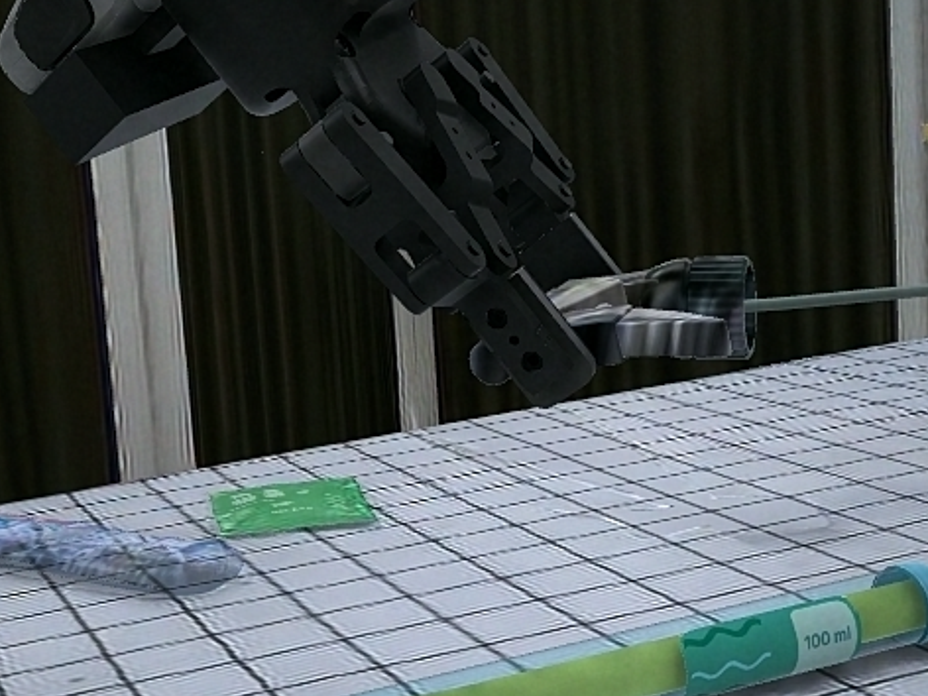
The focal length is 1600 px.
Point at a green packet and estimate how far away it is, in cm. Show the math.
Location: (268, 518)
Edges: (212, 515), (365, 497)
Size in the image = sqrt((365 - 212)^2 + (515 - 497)^2) = 154 px
Real size ≈ 8.8 cm
Depth = focal length * real size / size in the image = 1600 * 8.8 / 154 = 91.4 cm
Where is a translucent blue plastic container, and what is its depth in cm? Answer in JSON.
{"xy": [116, 563], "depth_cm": 79.0}
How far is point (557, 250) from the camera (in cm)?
51.9
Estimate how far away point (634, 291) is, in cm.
49.5
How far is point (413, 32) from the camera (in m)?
0.507
